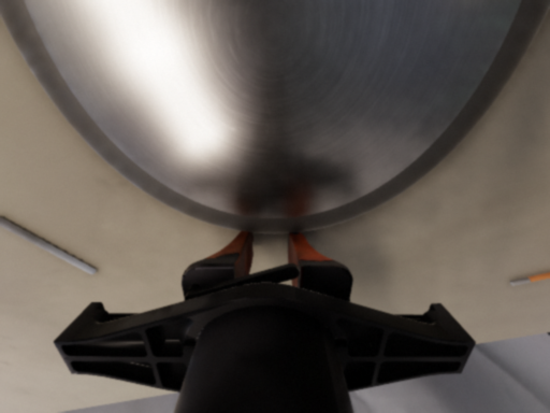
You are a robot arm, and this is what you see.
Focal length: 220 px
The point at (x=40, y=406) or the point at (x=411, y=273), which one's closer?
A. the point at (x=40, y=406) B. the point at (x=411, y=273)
B.
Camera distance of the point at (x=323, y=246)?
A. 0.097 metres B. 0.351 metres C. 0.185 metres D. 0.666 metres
C.
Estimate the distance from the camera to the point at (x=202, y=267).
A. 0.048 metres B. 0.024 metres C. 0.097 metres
C.
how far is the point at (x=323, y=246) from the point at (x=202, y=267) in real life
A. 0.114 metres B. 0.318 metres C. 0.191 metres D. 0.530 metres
A.
